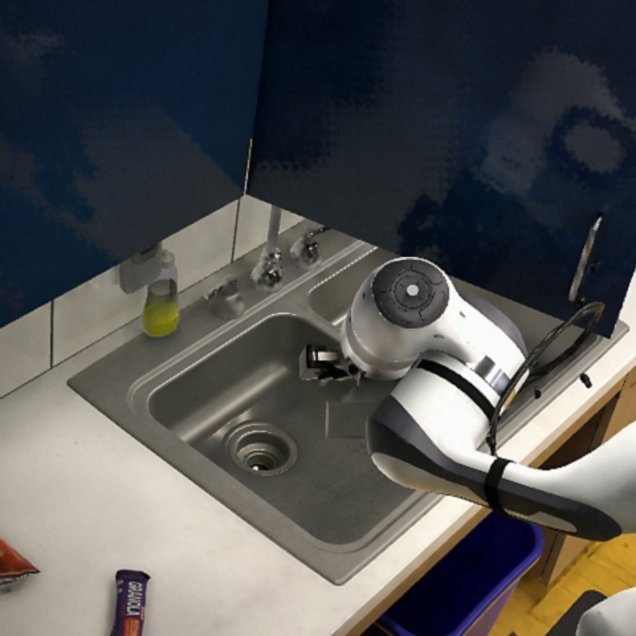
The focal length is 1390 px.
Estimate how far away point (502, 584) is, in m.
2.455
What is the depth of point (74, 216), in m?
1.378
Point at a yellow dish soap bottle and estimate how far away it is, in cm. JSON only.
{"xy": [158, 301], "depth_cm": 219.5}
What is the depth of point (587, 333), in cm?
143.4
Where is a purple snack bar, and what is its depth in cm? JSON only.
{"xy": [125, 614], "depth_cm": 181.1}
